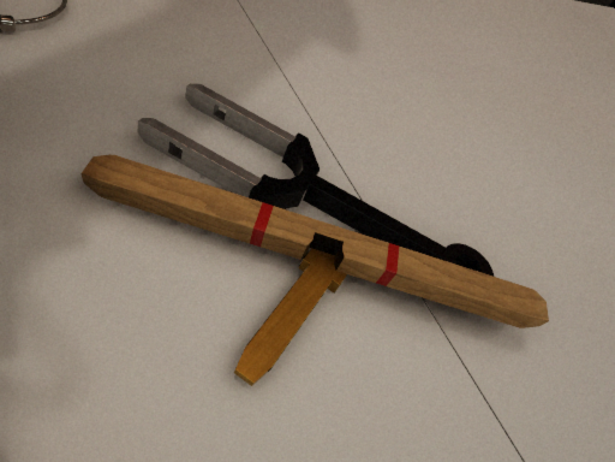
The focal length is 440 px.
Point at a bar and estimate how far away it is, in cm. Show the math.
Pixel: (167, 188)
Edge pixels: (84, 168), (547, 315)
Span in pixels = sqrt((547 - 84)**2 + (315 - 168)**2) = 486 px
Physical span ~ 16.6 cm
Distance from the camera = focal length * physical span / span in pixels = 440 * 16.6 / 486 = 15.0 cm
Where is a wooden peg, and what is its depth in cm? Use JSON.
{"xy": [315, 266], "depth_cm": 15.5}
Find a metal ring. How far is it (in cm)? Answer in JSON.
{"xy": [9, 25], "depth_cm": 18.6}
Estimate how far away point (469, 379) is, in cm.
15.5
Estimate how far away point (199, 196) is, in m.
0.149
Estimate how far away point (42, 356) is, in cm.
11.6
